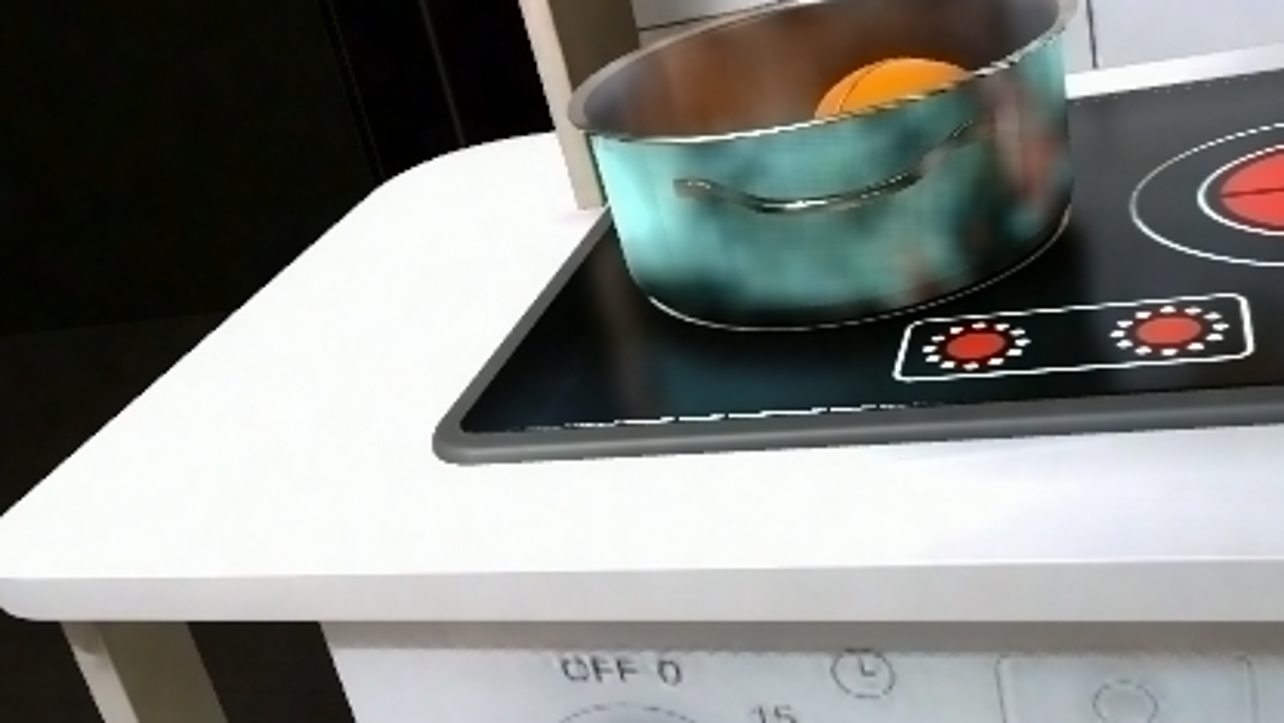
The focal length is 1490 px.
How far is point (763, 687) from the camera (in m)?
0.29
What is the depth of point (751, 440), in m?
0.30
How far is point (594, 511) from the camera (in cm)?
29.9
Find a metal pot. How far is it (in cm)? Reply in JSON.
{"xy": [754, 205], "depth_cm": 30.6}
